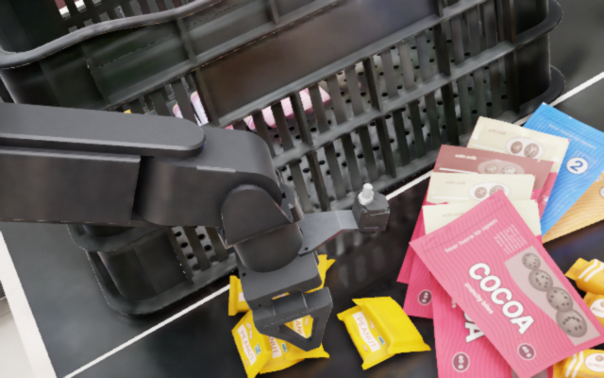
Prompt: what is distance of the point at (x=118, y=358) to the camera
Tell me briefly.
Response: Roughly 82.8 cm.

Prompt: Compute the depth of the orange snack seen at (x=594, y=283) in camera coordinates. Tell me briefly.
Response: I'd say 73.4 cm.

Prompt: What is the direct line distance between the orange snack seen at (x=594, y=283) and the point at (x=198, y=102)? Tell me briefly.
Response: It's about 56.2 cm.

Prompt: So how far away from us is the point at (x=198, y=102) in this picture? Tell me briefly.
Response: Roughly 108.2 cm.

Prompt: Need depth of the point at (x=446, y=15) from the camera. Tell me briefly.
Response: Maybe 82.1 cm.

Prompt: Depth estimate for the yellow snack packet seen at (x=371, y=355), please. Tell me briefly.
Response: About 74.4 cm.

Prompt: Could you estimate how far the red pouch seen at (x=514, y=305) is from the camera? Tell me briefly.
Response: The depth is 70.7 cm.

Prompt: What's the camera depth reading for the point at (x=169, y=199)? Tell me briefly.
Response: Depth: 62.2 cm.

